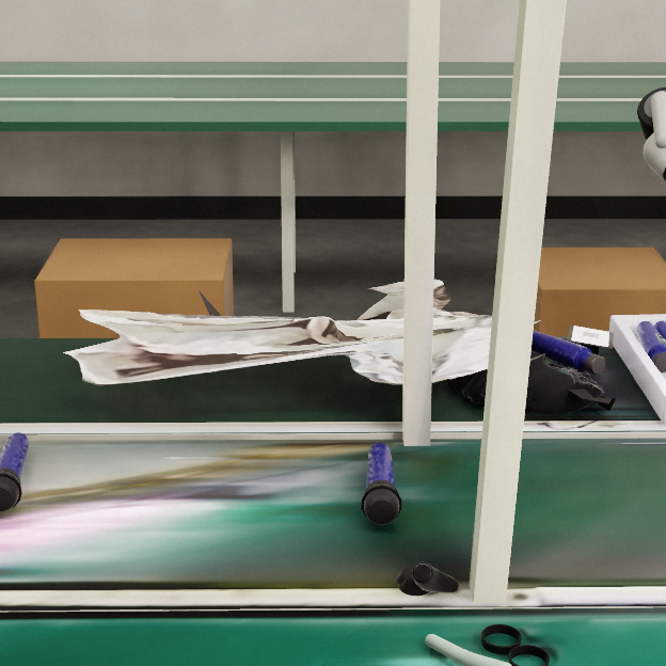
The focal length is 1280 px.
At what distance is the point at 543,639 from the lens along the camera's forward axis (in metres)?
1.39

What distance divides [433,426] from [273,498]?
308 mm

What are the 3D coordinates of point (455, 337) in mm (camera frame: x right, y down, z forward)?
(190, 8, 1998)

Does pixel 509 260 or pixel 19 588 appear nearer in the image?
pixel 509 260

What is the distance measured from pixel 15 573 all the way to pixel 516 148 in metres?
0.77

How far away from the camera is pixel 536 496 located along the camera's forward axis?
1701mm

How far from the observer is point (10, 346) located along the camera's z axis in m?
2.18

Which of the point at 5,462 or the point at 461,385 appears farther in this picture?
the point at 461,385

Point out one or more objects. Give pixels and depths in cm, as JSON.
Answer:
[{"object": "blue microphone", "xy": [376, 498], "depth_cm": 160.0}, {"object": "crumpled white wrapping", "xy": [236, 345], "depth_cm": 199.7}]

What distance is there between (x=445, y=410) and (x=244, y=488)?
0.37m

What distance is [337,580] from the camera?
1.50 m

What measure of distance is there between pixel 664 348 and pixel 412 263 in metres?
0.51

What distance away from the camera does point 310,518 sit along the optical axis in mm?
1645

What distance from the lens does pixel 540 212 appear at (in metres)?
1.28

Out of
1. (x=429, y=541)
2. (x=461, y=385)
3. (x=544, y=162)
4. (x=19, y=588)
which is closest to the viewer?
(x=544, y=162)

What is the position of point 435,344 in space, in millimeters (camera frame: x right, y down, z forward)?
(160, 18, 1988)

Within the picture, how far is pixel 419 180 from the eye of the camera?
1714 millimetres

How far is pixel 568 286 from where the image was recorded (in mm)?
3590
